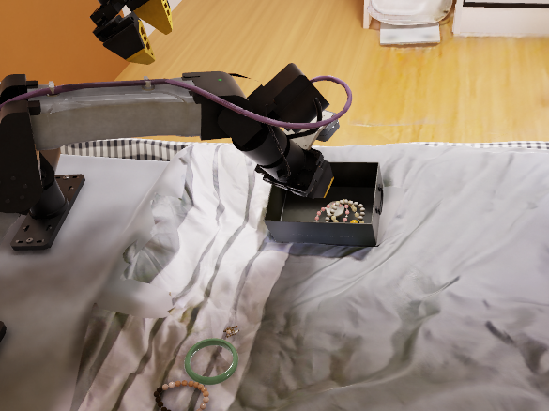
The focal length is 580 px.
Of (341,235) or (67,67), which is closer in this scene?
(341,235)

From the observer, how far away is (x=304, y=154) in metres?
0.821

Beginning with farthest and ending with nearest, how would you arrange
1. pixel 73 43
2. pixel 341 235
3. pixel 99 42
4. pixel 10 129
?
pixel 99 42 → pixel 73 43 → pixel 341 235 → pixel 10 129

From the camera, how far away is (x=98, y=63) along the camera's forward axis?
2558 millimetres

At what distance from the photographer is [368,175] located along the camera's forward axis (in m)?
0.994

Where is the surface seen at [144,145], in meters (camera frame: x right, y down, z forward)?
(-0.272, -0.125, 1.241)

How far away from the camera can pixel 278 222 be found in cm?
95.1

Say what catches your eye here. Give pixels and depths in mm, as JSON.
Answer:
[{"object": "white rectangular slab", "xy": [407, 38], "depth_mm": 2670}, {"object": "green bangle", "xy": [187, 362], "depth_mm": 815}]

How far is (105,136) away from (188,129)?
0.092m

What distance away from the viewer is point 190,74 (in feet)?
2.322

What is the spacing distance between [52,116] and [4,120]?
1.84 inches

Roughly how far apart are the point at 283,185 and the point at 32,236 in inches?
19.50

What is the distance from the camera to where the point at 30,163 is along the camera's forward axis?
633mm

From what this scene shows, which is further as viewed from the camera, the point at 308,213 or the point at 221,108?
the point at 308,213

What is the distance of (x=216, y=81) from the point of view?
703 mm

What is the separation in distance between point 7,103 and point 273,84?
0.299 m

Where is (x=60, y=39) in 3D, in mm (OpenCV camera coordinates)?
(-824, -640, 2308)

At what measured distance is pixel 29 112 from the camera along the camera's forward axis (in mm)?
613
